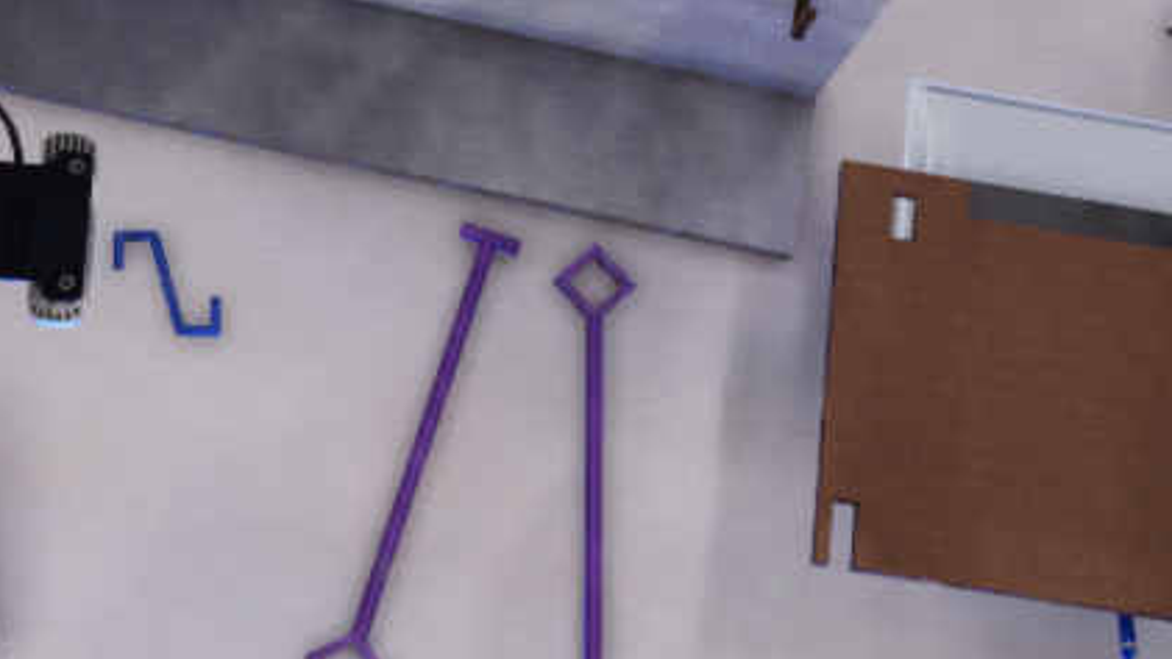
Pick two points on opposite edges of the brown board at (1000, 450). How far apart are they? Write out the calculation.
True span ≈ 19.0 cm
Endpoints: (990, 594), (1020, 189)
Span in pixels = √((1020 − 990)² + (594 − 189)²) = 406 px
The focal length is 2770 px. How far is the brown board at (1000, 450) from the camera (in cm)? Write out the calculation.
Depth = focal length × true span / span in pixels = 2770 × 19.0 / 406 = 129.6 cm
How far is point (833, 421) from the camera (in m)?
1.216
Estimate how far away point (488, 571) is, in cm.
129.7
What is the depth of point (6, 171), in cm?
106.6
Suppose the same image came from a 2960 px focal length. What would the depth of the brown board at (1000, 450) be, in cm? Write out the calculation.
Depth = focal length × true span / span in pixels = 2960 × 19.0 / 406 = 138.5 cm
